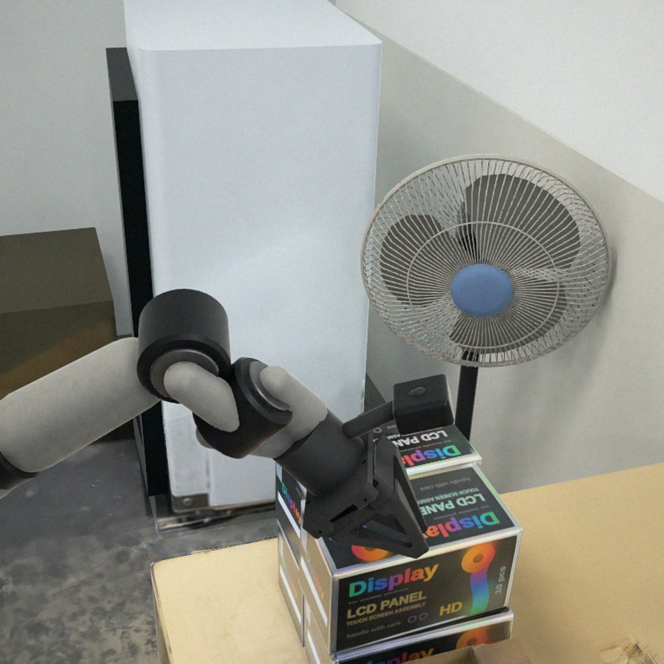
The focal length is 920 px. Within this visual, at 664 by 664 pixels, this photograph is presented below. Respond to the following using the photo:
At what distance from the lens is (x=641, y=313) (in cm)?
150.7

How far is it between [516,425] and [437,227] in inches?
25.61

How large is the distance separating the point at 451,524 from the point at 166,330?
351mm

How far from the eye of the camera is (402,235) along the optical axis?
1.529 meters

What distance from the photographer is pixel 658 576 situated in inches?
41.96

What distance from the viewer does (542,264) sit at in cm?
150.0

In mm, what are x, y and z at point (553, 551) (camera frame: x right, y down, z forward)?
(264, 261, 1098)

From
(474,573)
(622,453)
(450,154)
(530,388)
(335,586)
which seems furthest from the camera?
(450,154)

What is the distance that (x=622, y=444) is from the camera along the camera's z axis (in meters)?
1.608

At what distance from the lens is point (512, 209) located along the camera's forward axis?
1.529 m

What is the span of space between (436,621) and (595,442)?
3.048 feet

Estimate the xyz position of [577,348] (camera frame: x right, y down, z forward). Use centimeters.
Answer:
(45.4, 3.1, 171.1)

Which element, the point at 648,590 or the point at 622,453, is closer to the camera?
the point at 648,590

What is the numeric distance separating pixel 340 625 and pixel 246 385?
0.289 meters

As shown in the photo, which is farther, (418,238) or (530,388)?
(530,388)

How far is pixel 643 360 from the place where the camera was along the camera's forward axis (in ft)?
4.984

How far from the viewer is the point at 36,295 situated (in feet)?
7.854

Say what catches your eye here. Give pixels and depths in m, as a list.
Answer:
- fan (520, 226): 1.540 m
